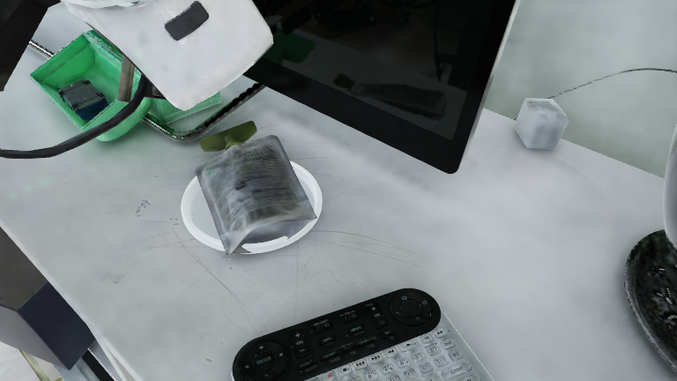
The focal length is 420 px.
Estimate depth: the sachet at (260, 199). Round it.
Answer: 32 centimetres.
what depth is the white block at (545, 116) at
Round it.
Answer: 43 centimetres.
What is the range offset of the spot at (21, 167) behind the spot at (113, 265)? Round it.
Answer: 8 centimetres.
What's the depth to the spot at (304, 251)? Round it.
Answer: 33 centimetres.
How far is the spot at (320, 295) from me, looking through this camera? Round it.
Answer: 30 centimetres.
Is the spot at (23, 335) nearer the camera than the spot at (206, 89) is?
Answer: No.
How far is the spot at (193, 85) from where the picture was taken? Round it.
Answer: 21 centimetres.
